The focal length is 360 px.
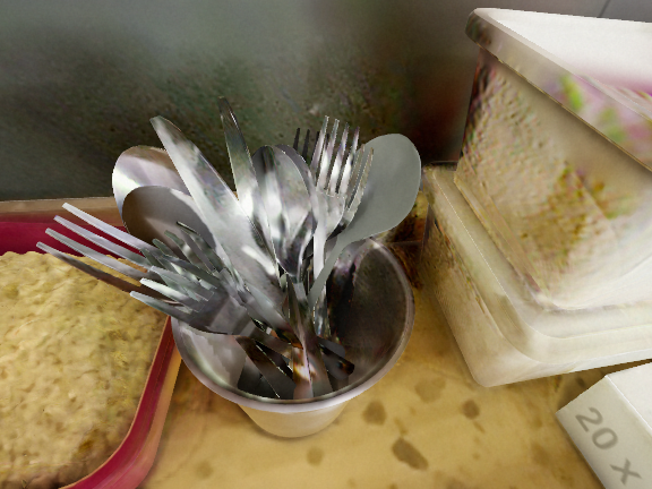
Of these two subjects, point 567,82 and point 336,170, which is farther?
point 336,170

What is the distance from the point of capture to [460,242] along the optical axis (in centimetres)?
25.3

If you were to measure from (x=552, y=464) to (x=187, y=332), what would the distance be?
0.272 meters

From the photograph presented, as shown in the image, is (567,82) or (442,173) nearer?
(567,82)

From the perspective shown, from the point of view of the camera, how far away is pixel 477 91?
244mm

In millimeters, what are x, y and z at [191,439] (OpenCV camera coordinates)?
(-91, 134, 253)

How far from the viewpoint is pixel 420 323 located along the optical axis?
33.1 centimetres

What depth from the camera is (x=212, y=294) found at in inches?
6.94

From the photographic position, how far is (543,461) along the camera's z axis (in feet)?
0.831

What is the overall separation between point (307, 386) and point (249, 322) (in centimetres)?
7.7

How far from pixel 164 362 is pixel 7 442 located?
8.2 cm

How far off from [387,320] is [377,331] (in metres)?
0.018

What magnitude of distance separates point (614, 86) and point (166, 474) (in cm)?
33.4

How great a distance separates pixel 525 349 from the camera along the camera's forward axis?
19.9cm

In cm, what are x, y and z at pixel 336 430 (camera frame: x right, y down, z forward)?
(0.9, 13.6, 26.2)

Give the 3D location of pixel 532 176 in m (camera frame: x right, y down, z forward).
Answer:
(0.121, -0.040, 0.201)

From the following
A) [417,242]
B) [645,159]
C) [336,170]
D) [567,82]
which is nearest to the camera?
[645,159]

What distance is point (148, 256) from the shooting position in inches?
6.34

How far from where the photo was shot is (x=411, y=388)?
11.28 inches

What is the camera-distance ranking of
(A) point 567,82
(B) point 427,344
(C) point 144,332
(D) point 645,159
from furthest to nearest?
(B) point 427,344, (C) point 144,332, (A) point 567,82, (D) point 645,159

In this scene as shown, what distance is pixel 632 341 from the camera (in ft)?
0.657

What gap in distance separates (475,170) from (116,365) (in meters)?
0.277
